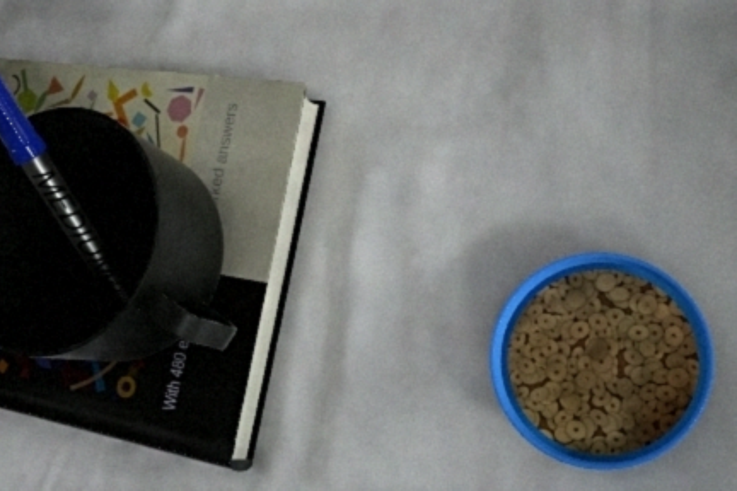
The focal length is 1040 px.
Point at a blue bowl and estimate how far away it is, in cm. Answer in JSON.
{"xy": [620, 382], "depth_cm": 47.9}
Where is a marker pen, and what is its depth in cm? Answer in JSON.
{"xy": [74, 220], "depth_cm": 53.7}
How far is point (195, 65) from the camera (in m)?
0.63
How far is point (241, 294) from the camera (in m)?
0.56
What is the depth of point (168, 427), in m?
0.57
